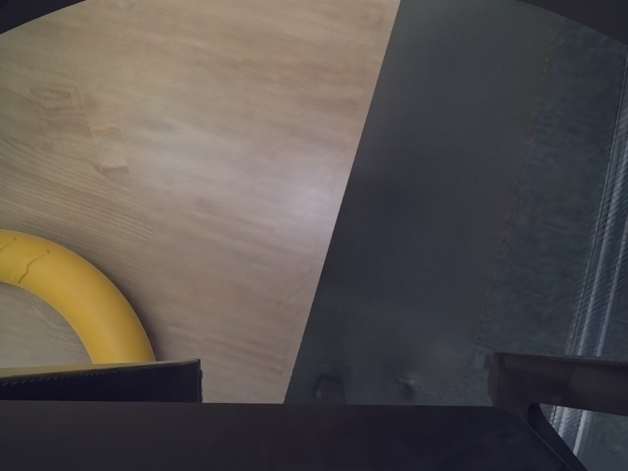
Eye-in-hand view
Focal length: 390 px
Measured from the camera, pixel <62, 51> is 33.8 centimetres away.
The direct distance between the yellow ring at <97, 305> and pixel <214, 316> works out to 8.4 centimetres.
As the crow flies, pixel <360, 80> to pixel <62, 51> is 26.0 centimetres.
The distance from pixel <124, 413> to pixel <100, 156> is 35.2 centimetres.
